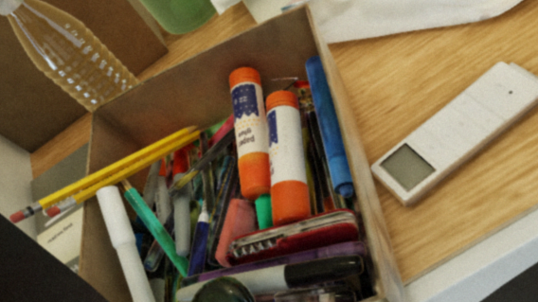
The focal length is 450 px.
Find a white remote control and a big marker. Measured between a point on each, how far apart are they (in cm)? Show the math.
White remote control: pixel (481, 124), depth ~ 33.2 cm
Big marker: pixel (297, 277), depth ~ 27.6 cm
Difference in the image plane ~ 17.2 cm
Depth difference = 33.2 - 27.6 = 5.6 cm
Straight-line distance = sqrt(difference in the image plane**2 + depth difference**2) = sqrt(17.2**2 + 5.6**2) = 18.1 cm
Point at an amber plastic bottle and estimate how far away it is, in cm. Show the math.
Position in the image: (37, 32)
Edge pixels: (45, 75), (90, 30)
Size in pixels = sqrt((90 - 45)**2 + (75 - 30)**2) = 64 px
Actual size ~ 5.8 cm
Distance from the camera = focal length * actual size / size in pixels = 450 * 5.8 / 64 = 40.8 cm
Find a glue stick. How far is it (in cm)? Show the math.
Position in the image: (252, 129)
Edge pixels: (233, 113), (265, 109)
Size in pixels = sqrt((265 - 233)**2 + (113 - 109)**2) = 32 px
Actual size ~ 2.5 cm
Distance from the camera = focal length * actual size / size in pixels = 450 * 2.5 / 32 = 35.2 cm
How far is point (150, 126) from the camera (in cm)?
40.6
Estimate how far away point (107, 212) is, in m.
0.325
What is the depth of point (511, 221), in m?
0.316
